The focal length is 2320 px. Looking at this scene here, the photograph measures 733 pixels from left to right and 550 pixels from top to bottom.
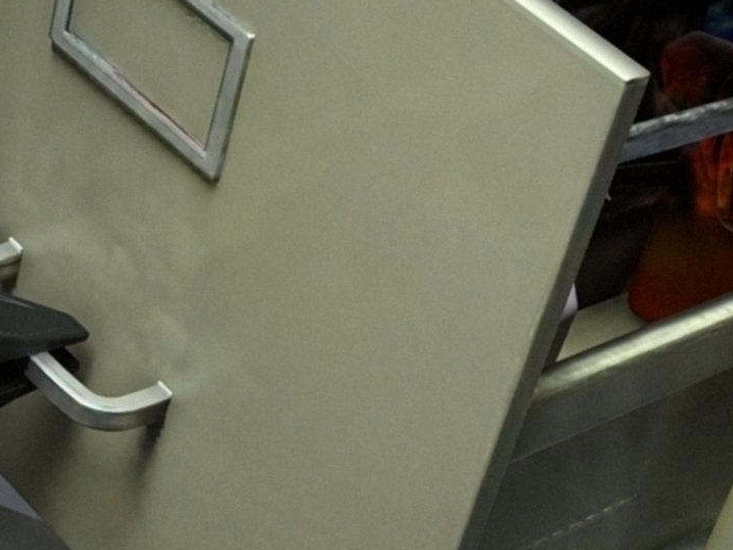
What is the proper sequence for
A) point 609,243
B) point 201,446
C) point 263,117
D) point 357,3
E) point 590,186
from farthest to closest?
point 609,243
point 201,446
point 263,117
point 357,3
point 590,186

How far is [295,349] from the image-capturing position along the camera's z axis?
719 millimetres

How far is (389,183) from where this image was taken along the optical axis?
0.67m

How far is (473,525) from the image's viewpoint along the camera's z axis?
26.95 inches

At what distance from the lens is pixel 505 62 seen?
2.043ft

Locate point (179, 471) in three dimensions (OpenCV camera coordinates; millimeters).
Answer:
(-63, 66, 781)

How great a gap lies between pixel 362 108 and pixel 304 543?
6.00 inches

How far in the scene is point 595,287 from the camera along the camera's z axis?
1006 millimetres

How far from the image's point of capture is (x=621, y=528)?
0.80 meters

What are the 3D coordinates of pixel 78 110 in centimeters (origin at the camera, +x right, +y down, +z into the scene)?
(-9.5, -5.4, 77.2)

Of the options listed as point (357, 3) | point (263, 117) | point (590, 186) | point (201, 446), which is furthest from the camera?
point (201, 446)

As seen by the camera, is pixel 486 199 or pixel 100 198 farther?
pixel 100 198

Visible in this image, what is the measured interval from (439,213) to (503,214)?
26 mm

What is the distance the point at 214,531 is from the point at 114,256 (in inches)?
3.85

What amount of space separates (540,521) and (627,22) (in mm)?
346

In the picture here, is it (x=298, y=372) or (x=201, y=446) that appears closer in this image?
(x=298, y=372)

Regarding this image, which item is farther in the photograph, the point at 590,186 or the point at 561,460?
the point at 561,460

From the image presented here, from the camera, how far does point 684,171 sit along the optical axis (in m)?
0.97

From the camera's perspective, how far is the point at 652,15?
979mm

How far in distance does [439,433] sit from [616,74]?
5.36 inches

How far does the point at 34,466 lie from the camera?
2.783ft

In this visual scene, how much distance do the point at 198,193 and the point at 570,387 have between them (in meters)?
0.14

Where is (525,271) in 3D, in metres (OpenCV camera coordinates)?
(0.044, -0.001, 0.637)
